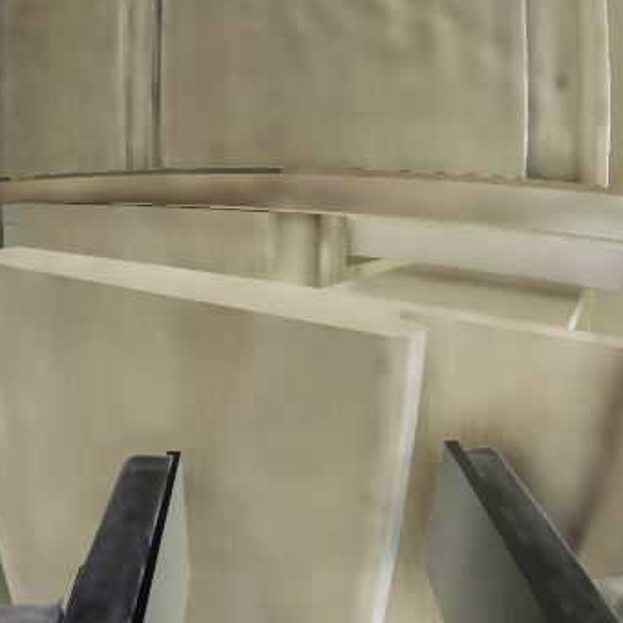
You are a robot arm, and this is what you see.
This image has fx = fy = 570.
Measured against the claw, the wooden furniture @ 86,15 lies left.
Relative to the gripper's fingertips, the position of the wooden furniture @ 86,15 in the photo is higher.
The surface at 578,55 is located 242 millimeters from the end effector's fingertips.
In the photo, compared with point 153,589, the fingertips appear higher.
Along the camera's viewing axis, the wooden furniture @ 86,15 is 368 millimeters out.
